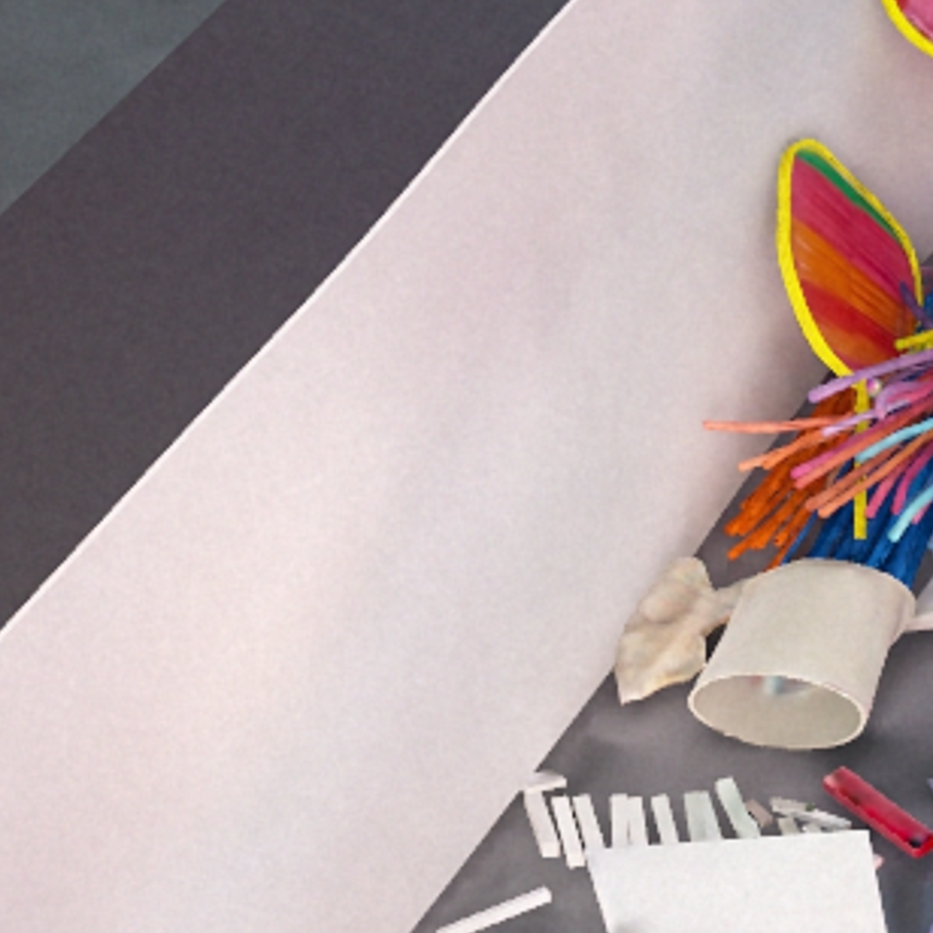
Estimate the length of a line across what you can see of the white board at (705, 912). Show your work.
True size ≈ 17.4 cm
Edges: (605, 922), (878, 896)
Size in pixels = √((878 − 605)² + (922 − 896)²) = 274 px
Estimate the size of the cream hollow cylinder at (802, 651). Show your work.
True size ≈ 13.7 cm
Edges: (761, 744), (843, 560)
Size in pixels = √((843 − 761)² + (744 − 560)²) = 201 px
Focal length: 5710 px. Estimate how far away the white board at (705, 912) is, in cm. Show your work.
Depth = focal length × true size ÷ size in pixels = 5710 × 17.4 ÷ 274 = 362.6 cm
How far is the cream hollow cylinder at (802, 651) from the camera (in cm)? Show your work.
Depth = focal length × true size ÷ size in pixels = 5710 × 13.7 ÷ 201 = 389.2 cm
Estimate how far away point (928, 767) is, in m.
3.741
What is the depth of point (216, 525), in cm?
343.2
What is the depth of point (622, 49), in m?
3.790
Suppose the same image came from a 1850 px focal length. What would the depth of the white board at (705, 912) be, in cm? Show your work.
Depth = focal length × true size ÷ size in pixels = 1850 × 17.4 ÷ 274 = 117.5 cm
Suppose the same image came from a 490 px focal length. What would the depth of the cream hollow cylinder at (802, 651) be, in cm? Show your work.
Depth = focal length × true size ÷ size in pixels = 490 × 13.7 ÷ 201 = 33.4 cm
